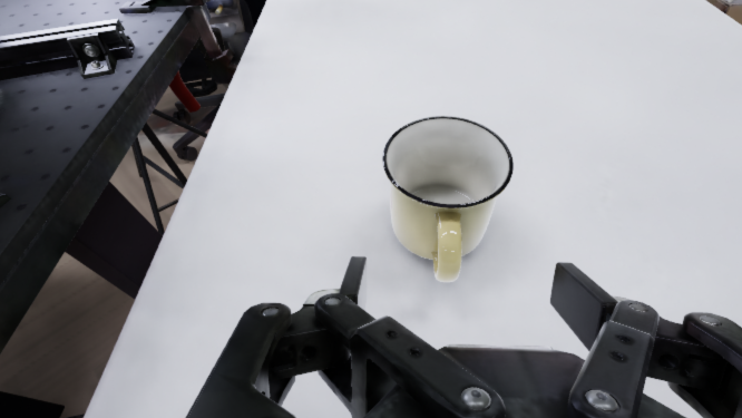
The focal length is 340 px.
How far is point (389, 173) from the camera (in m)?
0.245
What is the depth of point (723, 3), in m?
1.119
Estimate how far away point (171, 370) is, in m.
0.246
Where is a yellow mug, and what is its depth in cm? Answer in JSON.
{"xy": [427, 183], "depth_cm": 33.6}
